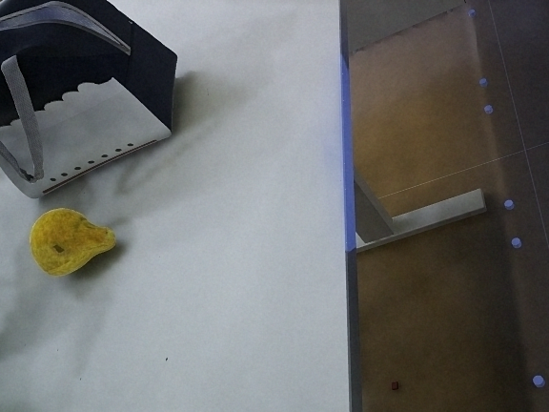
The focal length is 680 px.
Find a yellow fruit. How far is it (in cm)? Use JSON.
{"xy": [64, 254], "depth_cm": 71.8}
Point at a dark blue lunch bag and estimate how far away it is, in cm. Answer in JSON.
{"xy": [88, 63], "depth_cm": 74.6}
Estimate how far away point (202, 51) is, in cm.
93.2
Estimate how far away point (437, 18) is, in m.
2.030
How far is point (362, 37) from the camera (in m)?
2.091
